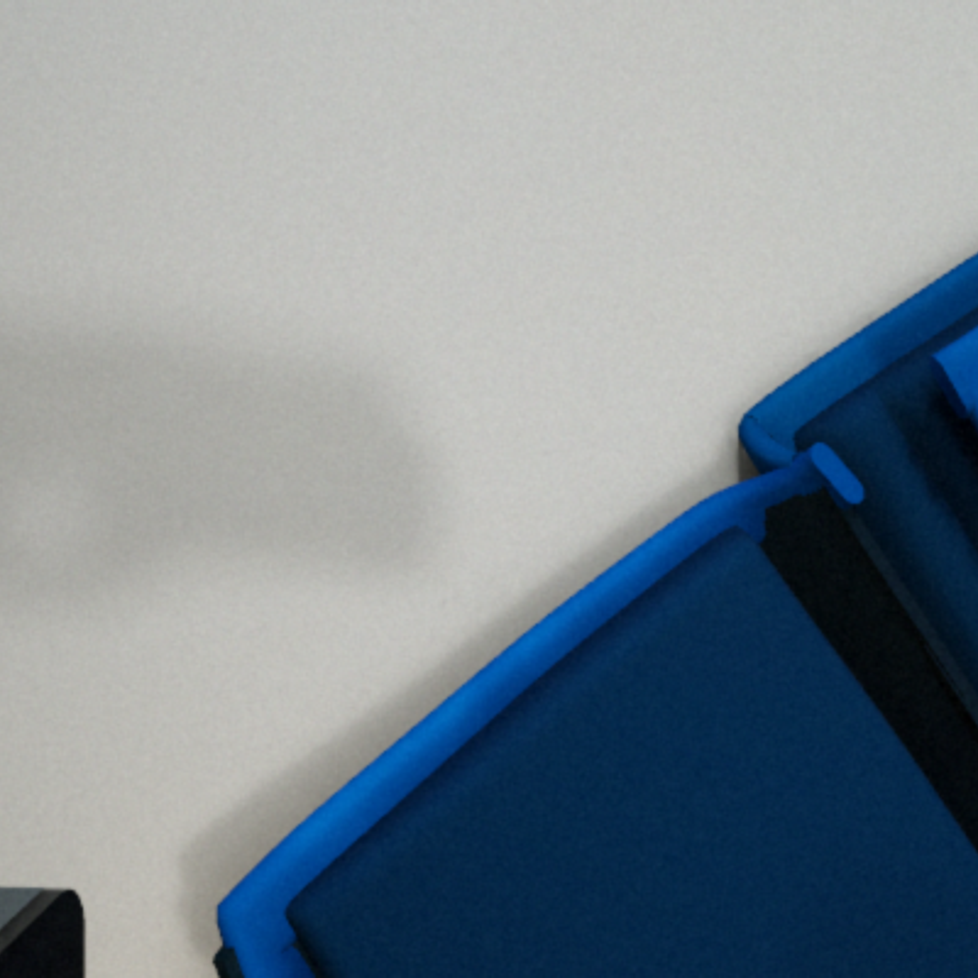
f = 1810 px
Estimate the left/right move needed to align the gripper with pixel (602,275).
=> Left by 1.3 cm
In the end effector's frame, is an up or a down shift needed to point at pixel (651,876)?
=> Down
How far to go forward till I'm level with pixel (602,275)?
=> ~17.1 cm
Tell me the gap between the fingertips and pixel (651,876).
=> ~13.3 cm
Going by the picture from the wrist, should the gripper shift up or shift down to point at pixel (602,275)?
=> Up
